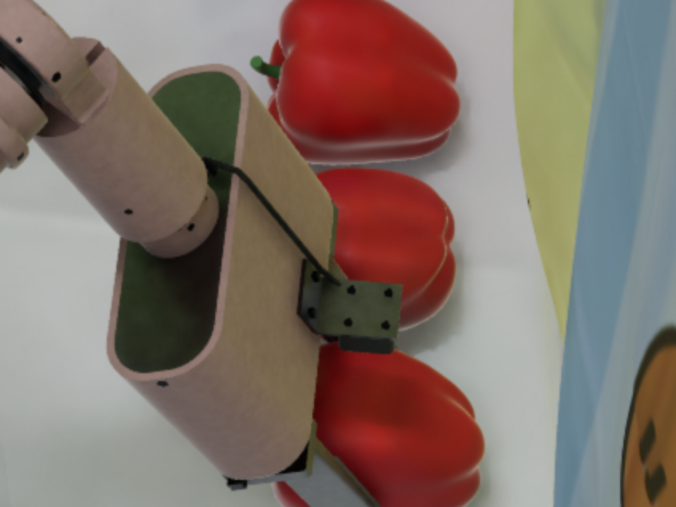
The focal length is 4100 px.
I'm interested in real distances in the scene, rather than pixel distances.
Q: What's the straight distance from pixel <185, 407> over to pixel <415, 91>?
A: 1.0 feet.
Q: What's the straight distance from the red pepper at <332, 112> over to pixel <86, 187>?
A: 0.9 feet.
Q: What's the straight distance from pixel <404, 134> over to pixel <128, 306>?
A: 0.9 feet.
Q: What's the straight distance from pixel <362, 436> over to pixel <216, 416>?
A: 0.5 feet.
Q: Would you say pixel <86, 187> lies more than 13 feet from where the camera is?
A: Nope.
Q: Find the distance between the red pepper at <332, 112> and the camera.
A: 6.2 feet.
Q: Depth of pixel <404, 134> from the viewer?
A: 6.3 feet.
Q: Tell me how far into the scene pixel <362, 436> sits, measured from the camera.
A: 5.9 feet.
